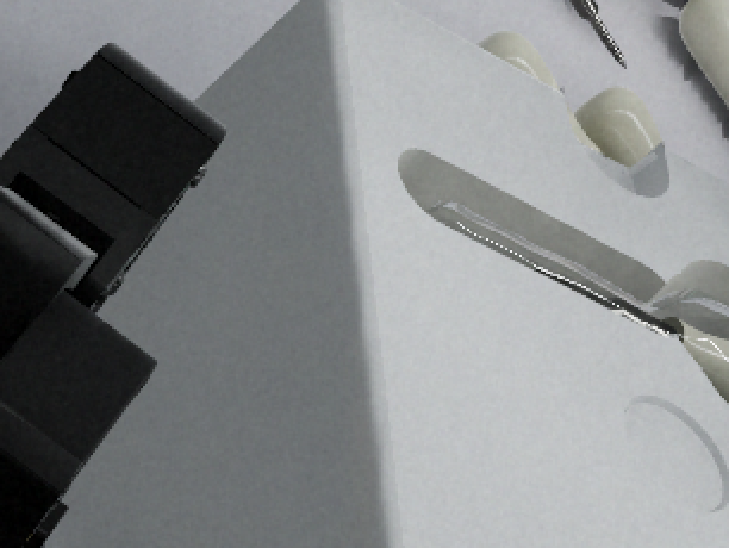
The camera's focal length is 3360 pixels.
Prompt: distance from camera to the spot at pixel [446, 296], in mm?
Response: 670 mm

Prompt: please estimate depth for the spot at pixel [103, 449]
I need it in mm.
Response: 708 mm

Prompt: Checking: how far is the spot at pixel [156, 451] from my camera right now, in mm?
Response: 690 mm

